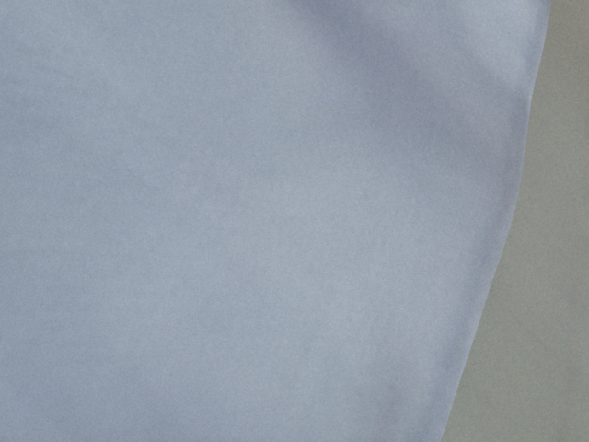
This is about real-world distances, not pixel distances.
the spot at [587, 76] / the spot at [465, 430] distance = 24.2 centimeters.
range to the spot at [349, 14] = 18.4 centimeters.
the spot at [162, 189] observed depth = 13.3 centimeters.
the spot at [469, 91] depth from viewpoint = 21.2 centimeters.
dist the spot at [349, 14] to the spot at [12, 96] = 9.0 centimeters.
